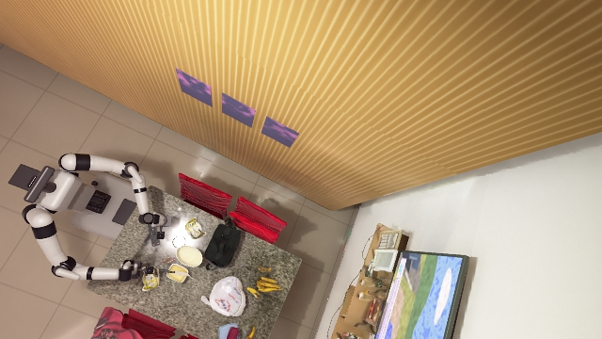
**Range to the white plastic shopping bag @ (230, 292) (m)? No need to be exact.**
2.1

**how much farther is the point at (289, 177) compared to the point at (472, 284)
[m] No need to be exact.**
1.3

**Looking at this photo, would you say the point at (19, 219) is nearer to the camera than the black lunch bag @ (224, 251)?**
No

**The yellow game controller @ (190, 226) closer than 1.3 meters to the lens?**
No

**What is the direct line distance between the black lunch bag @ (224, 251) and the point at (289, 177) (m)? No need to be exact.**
0.9

